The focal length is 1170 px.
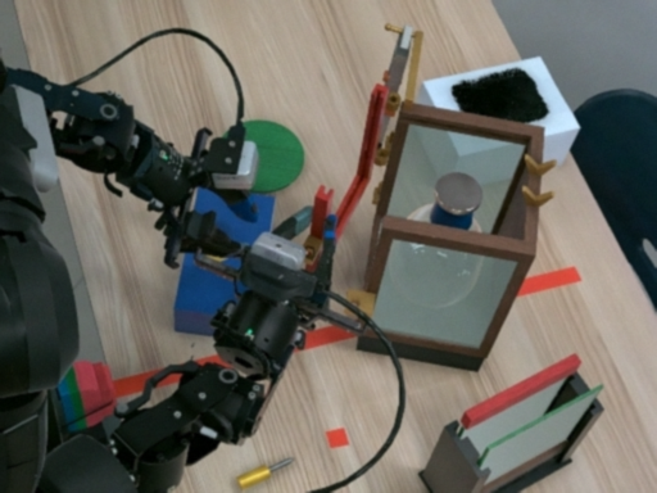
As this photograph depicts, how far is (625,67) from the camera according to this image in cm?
203.7

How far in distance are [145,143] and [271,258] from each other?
0.243m

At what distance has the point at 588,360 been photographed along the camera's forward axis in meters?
1.285

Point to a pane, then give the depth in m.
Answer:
[552,437], 1.138 m

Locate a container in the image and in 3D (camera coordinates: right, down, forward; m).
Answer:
(456, 207), at (0.121, -0.037, 1.115)

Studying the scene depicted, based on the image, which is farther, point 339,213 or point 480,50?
point 480,50

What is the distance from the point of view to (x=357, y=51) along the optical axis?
1.486m

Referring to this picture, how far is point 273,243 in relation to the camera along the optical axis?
0.956 meters

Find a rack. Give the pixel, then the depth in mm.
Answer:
(460, 471), 1094 mm

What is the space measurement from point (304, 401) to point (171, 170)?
285 mm

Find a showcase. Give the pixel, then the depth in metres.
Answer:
(466, 289), 1.120 metres

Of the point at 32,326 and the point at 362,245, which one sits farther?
the point at 362,245

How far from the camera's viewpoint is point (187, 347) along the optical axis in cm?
124.6

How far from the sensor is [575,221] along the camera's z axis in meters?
1.380

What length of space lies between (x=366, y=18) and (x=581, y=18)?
632 mm

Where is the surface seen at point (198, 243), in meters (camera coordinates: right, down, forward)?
(-0.130, -0.003, 1.171)

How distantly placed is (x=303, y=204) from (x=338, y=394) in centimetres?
24.1

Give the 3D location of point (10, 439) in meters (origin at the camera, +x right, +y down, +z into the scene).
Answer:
(-0.202, 0.123, 0.746)

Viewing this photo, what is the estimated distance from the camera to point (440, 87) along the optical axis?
4.480 ft

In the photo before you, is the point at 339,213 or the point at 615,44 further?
the point at 615,44

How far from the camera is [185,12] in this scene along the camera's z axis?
1.493 m
